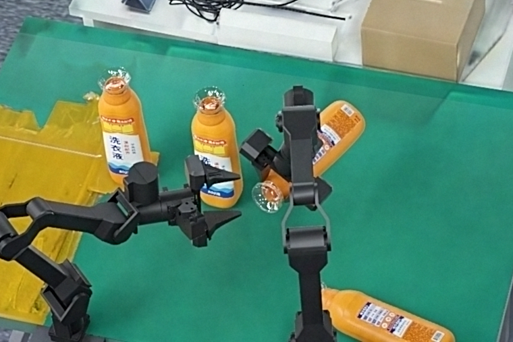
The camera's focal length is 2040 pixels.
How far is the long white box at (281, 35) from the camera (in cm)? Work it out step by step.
True size ≈ 26.9 cm
Edge pixels: (216, 25), (338, 45)
Apparent size = sqrt((338 - 216)^2 + (45 - 25)^2) = 124 px
Depth = focal length * true size / apparent size = 2040 * 26.9 / 124 = 442.5 cm
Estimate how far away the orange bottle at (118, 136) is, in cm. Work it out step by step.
True size ≈ 8.5 cm
Edge pixels: (104, 139), (145, 131)
Apparent size = sqrt((145 - 104)^2 + (139 - 131)^2) = 42 px
Depth = focal length * true size / apparent size = 2040 * 8.5 / 42 = 412.9 cm
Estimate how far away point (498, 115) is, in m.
4.244
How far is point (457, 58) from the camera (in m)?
4.272
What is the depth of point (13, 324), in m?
3.991
